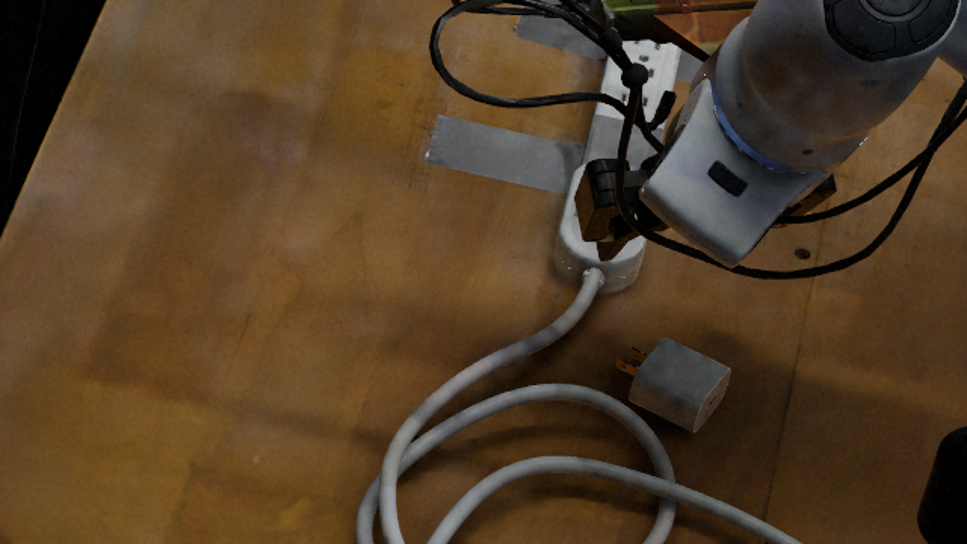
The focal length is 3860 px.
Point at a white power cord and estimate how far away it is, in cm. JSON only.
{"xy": [398, 461], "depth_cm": 206.1}
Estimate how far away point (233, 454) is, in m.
2.08
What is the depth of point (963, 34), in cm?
192.6
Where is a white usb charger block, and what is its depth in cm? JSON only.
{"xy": [686, 395], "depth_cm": 213.1}
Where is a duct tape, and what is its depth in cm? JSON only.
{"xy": [481, 144], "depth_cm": 230.4}
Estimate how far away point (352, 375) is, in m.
2.14
